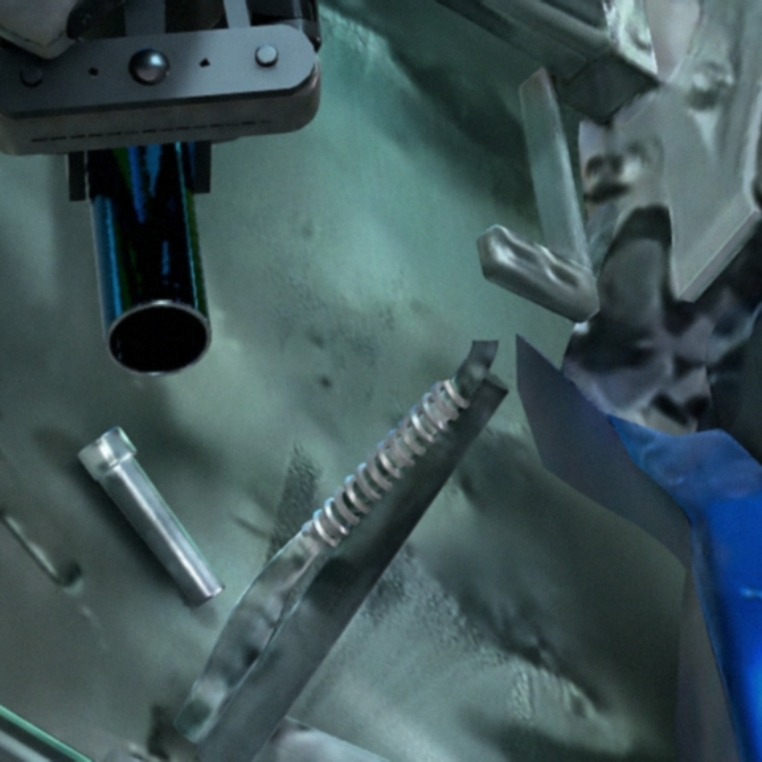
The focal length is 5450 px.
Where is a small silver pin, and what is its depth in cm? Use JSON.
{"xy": [173, 552], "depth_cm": 212.1}
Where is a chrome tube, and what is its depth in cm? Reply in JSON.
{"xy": [168, 339], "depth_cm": 209.4}
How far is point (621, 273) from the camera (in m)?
1.910
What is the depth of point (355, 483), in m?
1.976
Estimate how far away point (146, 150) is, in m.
2.111
